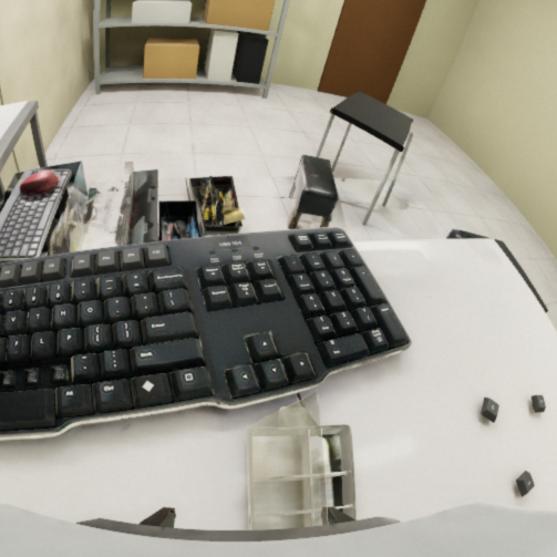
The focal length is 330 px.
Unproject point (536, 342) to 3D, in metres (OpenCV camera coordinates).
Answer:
(0.317, 0.075, 0.311)

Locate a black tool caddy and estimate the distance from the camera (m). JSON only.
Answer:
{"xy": [210, 227], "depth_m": 1.225}

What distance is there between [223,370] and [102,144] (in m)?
1.85

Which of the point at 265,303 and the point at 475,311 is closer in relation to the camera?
the point at 265,303

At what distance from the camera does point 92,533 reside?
0.047 ft

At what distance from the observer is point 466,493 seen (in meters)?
0.18

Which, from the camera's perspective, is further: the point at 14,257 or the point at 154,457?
the point at 14,257

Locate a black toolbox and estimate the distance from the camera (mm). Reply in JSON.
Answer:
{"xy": [188, 205], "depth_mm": 1239}

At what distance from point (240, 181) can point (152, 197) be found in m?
0.74

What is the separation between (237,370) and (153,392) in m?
0.05

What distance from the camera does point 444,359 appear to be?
0.26 meters

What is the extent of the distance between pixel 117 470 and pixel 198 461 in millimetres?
49

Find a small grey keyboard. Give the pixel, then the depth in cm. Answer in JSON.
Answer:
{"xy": [14, 240], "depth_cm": 46.5}

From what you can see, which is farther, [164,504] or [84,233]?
[84,233]

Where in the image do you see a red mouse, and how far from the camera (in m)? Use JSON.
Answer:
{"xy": [41, 184], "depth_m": 0.549}

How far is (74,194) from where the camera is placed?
0.63 m

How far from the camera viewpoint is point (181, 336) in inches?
7.83

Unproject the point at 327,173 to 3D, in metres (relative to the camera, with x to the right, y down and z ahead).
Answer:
(0.209, -0.442, 1.328)

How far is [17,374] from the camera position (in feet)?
0.51

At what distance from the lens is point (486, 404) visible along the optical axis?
22.6cm

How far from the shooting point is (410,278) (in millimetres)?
317
